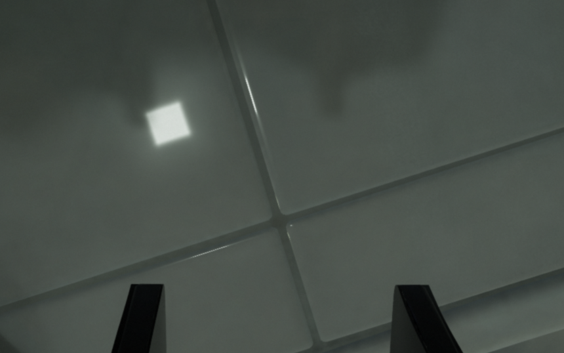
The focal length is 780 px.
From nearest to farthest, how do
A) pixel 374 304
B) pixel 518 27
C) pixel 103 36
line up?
pixel 103 36 < pixel 518 27 < pixel 374 304

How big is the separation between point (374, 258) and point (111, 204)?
9.4cm

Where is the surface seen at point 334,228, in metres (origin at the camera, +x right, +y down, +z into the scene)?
(0.018, 0.018, 0.272)

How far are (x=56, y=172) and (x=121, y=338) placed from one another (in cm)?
11.5

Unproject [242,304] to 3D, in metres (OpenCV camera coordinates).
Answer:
(-0.014, 0.046, 0.277)

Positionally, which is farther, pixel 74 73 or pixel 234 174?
pixel 234 174

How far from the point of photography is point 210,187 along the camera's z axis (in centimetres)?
25.9

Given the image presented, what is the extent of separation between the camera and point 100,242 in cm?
26.0

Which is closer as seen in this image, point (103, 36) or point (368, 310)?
point (103, 36)

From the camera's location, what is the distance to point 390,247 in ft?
0.913

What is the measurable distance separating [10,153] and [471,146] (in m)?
0.153

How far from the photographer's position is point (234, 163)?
10.13 inches

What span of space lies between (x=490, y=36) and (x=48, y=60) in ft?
0.459

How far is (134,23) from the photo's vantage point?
23.6 centimetres

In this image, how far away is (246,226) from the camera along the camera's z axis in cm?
26.7

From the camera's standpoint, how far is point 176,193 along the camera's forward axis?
25.8cm

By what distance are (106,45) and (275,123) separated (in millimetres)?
59

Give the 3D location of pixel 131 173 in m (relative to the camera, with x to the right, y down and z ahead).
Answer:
(-0.049, -0.001, 0.253)

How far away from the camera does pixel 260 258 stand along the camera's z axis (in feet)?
0.892

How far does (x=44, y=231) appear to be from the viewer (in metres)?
0.256

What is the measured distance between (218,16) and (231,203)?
63 millimetres

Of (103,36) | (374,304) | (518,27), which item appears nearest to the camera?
(103,36)

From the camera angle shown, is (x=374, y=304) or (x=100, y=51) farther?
(x=374, y=304)
